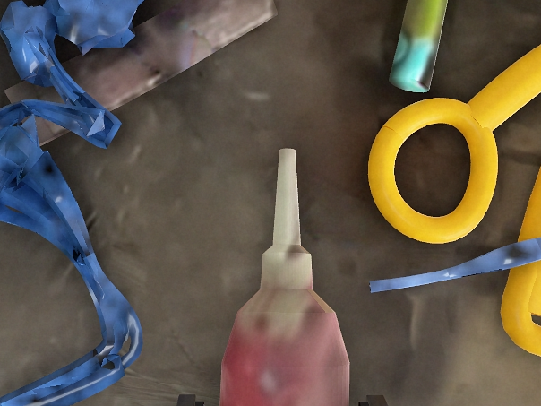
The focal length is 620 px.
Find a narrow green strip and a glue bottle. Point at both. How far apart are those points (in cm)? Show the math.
Narrow green strip: at (405, 71), depth ≈ 16.9 cm
Glue bottle: at (293, 371), depth ≈ 13.1 cm
Offset in the image plane ≈ 7.9 cm
Depth offset = 16.9 − 13.1 = 3.8 cm
Distance = √(offset in the image plane² + depth offset²) = √(7.9² + 3.8²) = 8.8 cm
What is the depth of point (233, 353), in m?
0.139
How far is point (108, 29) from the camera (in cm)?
16.5
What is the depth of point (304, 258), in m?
0.145
